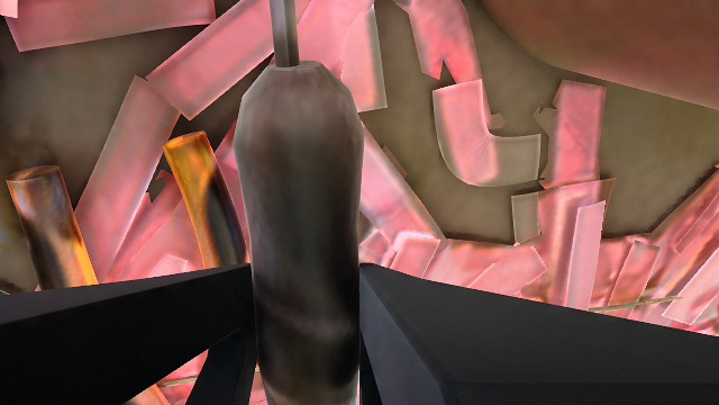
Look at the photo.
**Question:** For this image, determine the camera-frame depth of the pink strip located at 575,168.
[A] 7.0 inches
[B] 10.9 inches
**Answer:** A

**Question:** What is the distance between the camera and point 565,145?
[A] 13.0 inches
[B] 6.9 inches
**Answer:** B

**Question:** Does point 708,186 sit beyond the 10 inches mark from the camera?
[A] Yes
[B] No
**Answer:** B

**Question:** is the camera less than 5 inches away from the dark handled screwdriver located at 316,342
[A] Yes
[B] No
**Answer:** A

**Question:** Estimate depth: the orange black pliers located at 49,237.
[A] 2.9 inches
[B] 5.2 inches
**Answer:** B

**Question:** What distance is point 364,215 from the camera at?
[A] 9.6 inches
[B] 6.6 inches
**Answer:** B

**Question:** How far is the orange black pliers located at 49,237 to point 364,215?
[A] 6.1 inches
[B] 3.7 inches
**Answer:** B

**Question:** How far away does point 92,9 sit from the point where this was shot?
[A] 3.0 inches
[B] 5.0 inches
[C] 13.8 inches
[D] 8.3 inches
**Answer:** B

